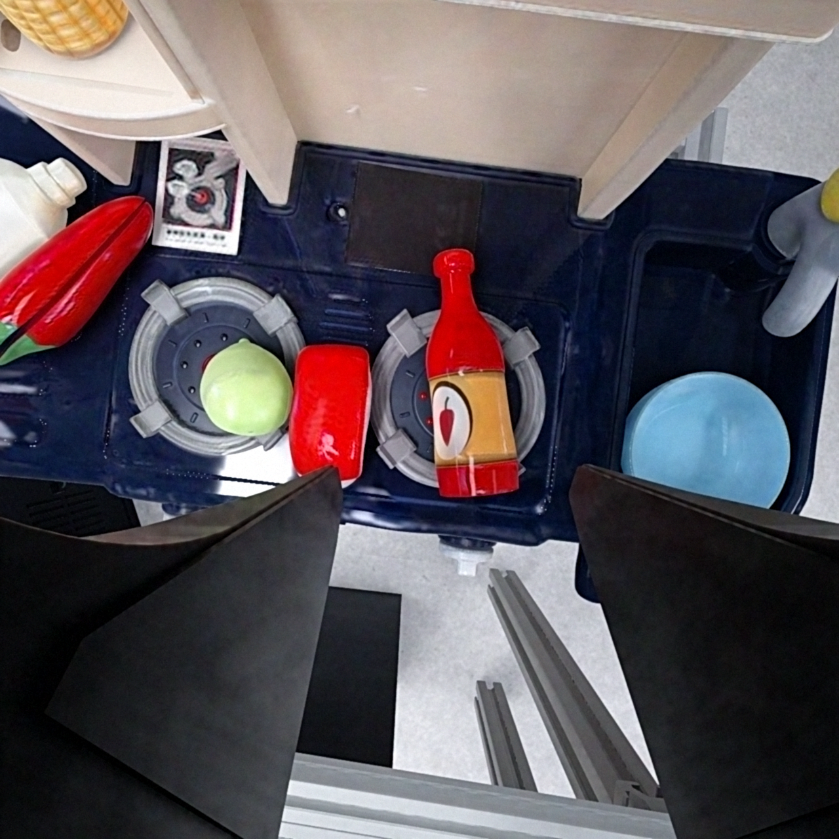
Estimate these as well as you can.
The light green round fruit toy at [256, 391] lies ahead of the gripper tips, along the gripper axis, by 3 in.
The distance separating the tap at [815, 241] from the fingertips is 7 in.
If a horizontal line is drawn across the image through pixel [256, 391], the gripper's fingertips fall below it.
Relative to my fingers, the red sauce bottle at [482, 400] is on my right.
